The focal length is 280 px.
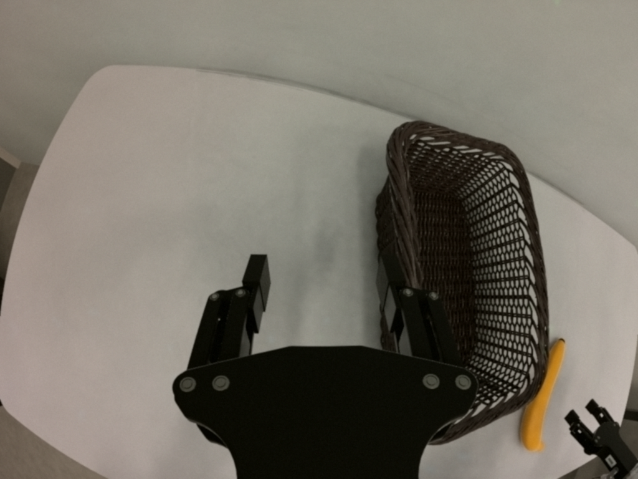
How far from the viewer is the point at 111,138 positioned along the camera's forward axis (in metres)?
0.299

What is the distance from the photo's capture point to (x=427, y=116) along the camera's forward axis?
1.215 ft

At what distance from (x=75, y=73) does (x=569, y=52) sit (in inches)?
30.79

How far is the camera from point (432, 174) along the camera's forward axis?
0.305 meters

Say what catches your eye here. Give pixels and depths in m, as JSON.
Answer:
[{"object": "dark brown basket", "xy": [426, 220], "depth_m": 0.336}]

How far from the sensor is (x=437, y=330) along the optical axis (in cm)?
9.0

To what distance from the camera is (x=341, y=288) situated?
1.006 ft

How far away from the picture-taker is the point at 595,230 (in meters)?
0.419

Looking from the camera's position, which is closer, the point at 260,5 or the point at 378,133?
the point at 260,5

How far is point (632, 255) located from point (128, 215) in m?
1.139

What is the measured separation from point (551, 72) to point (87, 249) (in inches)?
23.46

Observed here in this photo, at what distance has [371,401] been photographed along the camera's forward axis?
0.067 metres

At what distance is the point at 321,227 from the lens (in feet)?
1.043

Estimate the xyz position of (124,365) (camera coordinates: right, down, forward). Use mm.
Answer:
(-221, 143, 247)

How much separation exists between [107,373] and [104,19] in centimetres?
47.6

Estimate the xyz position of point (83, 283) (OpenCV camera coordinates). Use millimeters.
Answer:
(-283, 53, 257)

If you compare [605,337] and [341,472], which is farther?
[605,337]
